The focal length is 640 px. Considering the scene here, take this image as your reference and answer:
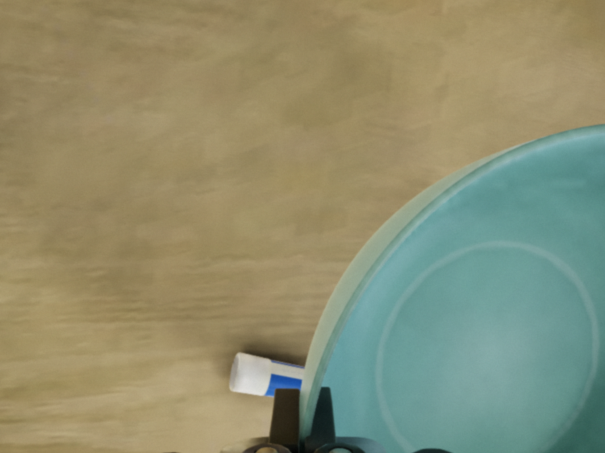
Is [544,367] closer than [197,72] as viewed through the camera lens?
Yes

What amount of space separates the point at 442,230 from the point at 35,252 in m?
0.182

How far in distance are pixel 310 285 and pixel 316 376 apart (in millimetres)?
167

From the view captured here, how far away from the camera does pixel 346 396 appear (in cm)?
21.9

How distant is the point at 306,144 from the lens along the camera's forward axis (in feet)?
1.019

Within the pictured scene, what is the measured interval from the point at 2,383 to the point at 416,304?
193mm

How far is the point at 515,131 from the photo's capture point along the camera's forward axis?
0.335 meters

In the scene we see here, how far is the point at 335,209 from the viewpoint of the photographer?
0.317 meters

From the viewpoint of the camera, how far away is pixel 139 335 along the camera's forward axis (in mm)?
302

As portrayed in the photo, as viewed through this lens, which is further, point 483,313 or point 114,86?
point 114,86

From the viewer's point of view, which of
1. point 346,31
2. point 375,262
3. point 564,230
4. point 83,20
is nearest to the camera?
point 375,262

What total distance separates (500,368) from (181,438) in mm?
161

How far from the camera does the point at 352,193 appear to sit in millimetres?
318

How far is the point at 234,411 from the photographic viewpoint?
316mm

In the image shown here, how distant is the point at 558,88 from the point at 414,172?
92mm

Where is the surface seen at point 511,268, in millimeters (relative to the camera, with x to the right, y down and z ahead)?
(75, 15, 231)

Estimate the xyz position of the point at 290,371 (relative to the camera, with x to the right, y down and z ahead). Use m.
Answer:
(-0.006, 0.069, 0.305)

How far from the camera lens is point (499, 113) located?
33.2 centimetres

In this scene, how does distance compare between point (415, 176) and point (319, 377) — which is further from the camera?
point (415, 176)

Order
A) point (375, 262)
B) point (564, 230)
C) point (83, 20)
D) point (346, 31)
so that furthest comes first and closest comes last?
point (346, 31), point (83, 20), point (564, 230), point (375, 262)

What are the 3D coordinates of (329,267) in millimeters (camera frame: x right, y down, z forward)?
(13, 20, 319)

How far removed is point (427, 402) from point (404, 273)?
49 mm

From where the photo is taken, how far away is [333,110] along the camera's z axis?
31.2 centimetres
